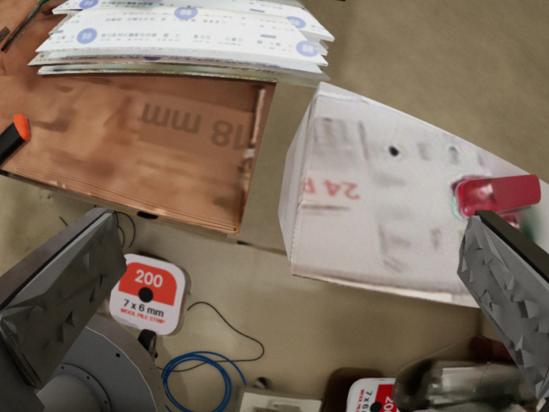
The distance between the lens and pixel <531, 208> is 44.2 cm.
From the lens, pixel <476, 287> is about 5.8 cm away.
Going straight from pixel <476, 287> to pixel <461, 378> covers 151.4 cm.
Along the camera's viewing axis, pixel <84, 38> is 33.6 cm out.
